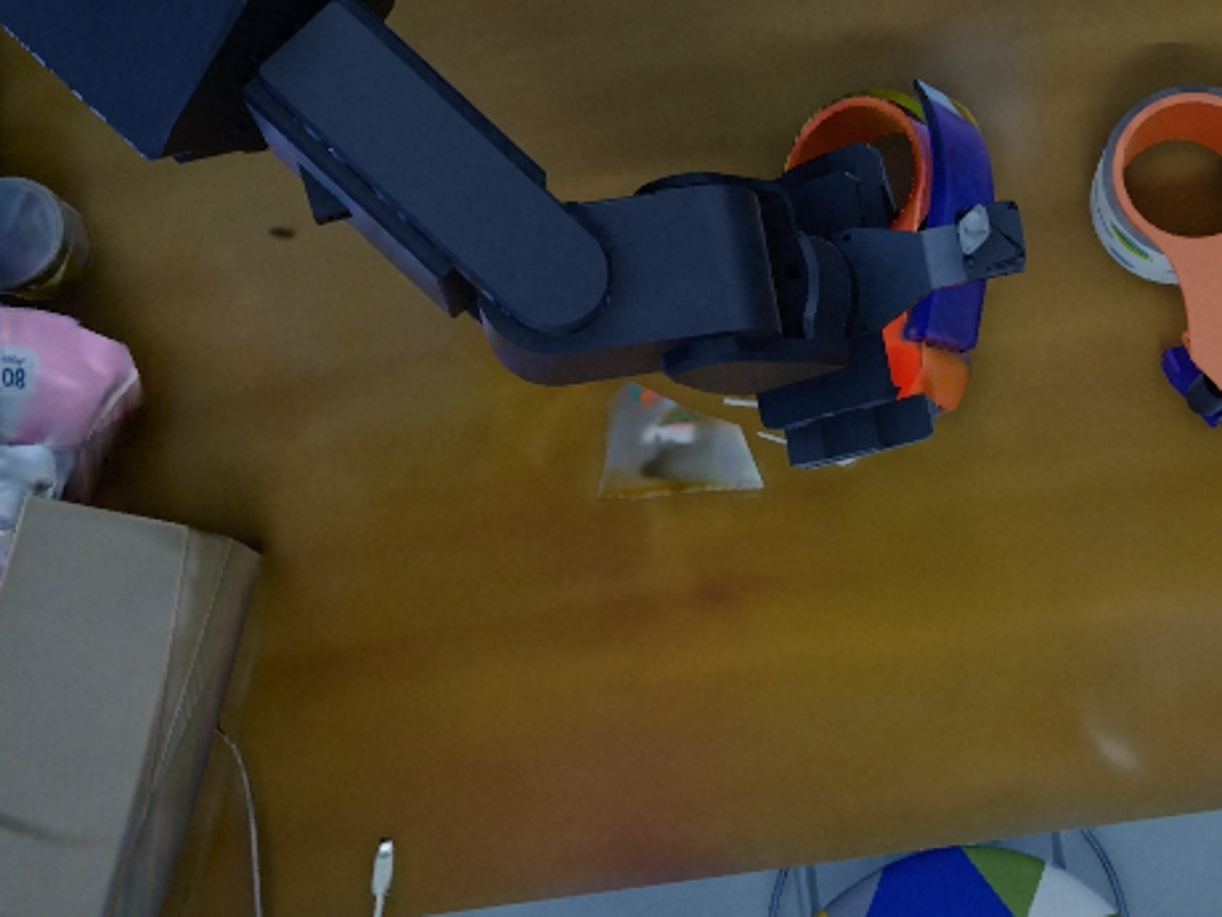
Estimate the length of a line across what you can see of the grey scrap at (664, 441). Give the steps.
Actual size ≈ 7.2 cm
Endpoints: (607, 441), (744, 441)
Size in pixels = 744 − 607 = 137 px
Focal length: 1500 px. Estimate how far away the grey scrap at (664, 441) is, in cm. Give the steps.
Depth = focal length × actual size ÷ size in pixels = 1500 × 7.2 ÷ 137 = 78.8 cm
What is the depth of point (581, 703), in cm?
76.9
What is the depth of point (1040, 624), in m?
0.753
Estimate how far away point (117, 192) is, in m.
0.825
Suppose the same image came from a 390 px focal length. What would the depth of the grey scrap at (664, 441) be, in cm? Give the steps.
Depth = focal length × actual size ÷ size in pixels = 390 × 7.2 ÷ 137 = 20.5 cm
